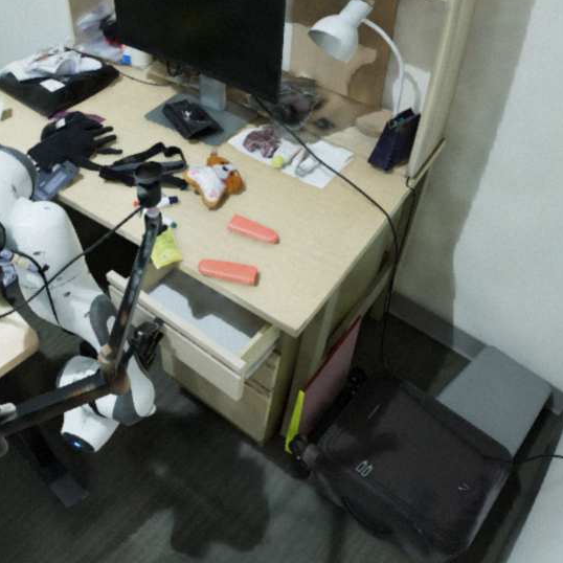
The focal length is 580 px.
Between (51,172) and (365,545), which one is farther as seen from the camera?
(365,545)

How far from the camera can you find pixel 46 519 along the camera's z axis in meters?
1.495

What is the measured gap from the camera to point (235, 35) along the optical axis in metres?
1.238

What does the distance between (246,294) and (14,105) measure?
0.992 m

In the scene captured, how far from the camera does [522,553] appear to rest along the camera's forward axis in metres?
1.383

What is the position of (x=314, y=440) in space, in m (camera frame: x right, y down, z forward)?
(0.113, 0.489, 1.770)

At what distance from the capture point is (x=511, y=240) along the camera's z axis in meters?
1.640

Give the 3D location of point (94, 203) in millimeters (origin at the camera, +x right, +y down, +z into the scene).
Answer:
(-424, -183, 1277)

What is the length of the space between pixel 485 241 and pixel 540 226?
0.195m

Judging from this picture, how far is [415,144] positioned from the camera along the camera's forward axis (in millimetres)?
1349

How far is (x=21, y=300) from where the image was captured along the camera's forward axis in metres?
2.008

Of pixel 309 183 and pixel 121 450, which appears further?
pixel 121 450

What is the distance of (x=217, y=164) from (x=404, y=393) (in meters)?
0.854

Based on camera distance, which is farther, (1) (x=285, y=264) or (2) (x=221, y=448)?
(2) (x=221, y=448)

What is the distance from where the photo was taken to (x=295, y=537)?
1560 mm

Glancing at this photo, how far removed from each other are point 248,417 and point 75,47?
4.302 feet

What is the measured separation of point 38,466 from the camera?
152.2 cm
